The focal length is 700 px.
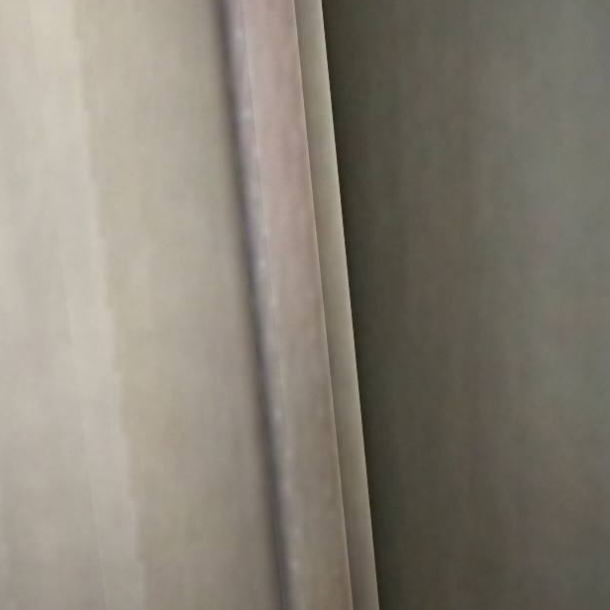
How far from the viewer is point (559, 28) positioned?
0.196 feet

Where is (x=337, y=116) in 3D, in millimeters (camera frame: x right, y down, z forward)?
(4, -26, 95)

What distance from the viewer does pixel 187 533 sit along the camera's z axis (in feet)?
0.20

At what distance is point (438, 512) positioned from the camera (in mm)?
80

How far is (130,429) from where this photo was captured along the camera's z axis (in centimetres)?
5.8

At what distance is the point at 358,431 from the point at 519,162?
3.1cm

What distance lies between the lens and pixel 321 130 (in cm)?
6.6

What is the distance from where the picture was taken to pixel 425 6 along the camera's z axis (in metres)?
0.07

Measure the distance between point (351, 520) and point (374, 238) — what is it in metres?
0.04

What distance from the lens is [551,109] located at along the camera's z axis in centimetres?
6.1

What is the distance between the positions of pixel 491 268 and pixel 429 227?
0.034 ft

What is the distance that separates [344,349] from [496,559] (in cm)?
2.7

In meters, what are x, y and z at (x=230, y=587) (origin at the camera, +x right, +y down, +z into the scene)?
(-0.006, 0.024, 0.061)

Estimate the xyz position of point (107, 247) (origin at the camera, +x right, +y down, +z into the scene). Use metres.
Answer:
(-0.016, -0.005, 0.057)

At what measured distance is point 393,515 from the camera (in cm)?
8.8

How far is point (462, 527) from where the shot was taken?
0.08 metres

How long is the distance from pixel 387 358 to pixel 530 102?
36mm
